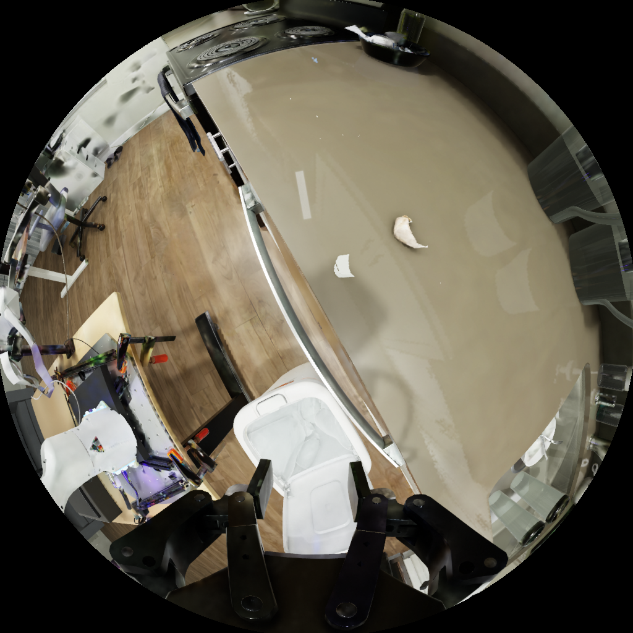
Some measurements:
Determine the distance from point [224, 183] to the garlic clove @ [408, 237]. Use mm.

roughly 1425 millimetres

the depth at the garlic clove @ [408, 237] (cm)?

20.2 centimetres.

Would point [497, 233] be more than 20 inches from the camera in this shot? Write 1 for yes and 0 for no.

0

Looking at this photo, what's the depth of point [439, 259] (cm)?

21.5 centimetres, roughly.

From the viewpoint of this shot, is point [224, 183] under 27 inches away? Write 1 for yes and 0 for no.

0

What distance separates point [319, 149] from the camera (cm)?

Somewhere near 22.3 centimetres.

